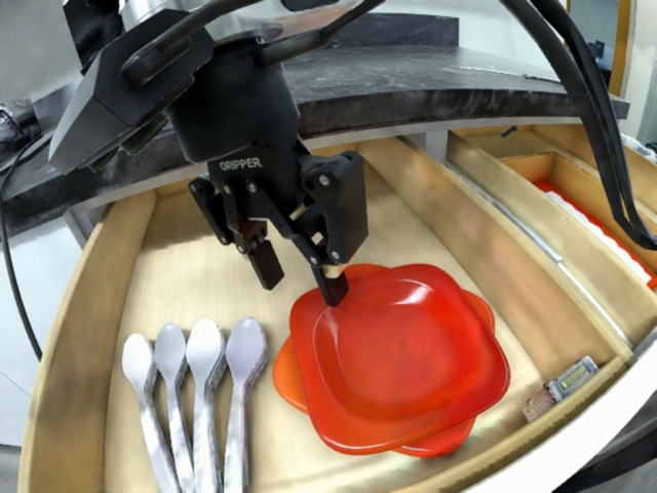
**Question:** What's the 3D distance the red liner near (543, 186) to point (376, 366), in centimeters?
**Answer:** approximately 37.3 cm

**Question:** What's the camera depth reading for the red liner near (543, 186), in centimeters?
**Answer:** approximately 38.6 cm

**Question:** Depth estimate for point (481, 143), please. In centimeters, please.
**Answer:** approximately 54.0 cm

